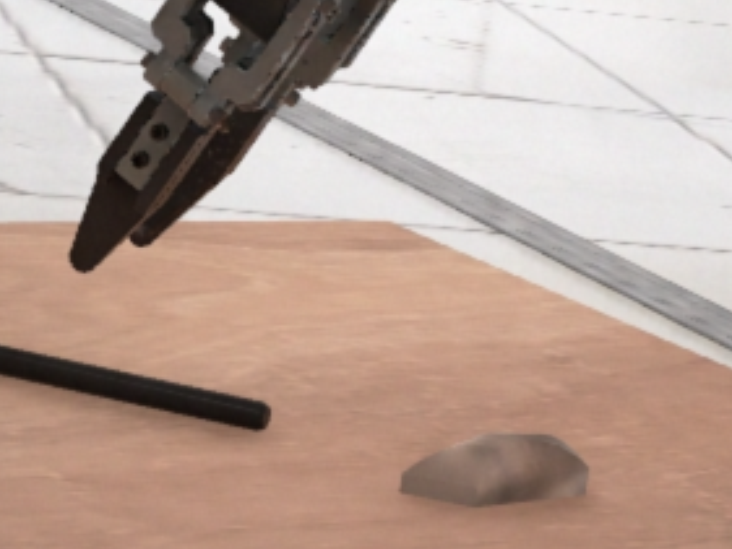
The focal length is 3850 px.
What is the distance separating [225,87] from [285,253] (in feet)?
1.00

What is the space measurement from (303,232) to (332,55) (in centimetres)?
28.5

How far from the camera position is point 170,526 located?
1027mm

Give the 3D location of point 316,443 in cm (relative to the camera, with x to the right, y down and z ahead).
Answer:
(-1.5, 5.0, 112.8)

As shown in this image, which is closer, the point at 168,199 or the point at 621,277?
the point at 168,199

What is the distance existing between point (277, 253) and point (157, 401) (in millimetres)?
241

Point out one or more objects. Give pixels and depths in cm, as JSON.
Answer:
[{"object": "pebble", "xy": [459, 477], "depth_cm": 108.4}, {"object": "black pen", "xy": [134, 383], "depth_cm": 113.9}]

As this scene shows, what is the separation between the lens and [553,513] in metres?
1.09

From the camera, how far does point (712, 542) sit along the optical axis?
1081 mm

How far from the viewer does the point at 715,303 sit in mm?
1408

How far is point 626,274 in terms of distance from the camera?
56.56 inches

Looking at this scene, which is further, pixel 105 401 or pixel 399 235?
pixel 399 235

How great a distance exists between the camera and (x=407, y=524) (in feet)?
3.47

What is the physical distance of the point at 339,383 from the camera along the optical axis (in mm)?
1201

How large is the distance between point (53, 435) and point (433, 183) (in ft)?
1.58

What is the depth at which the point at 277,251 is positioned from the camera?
1376mm

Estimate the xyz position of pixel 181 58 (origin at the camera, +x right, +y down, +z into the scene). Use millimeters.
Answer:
(-52, -60, 1077)
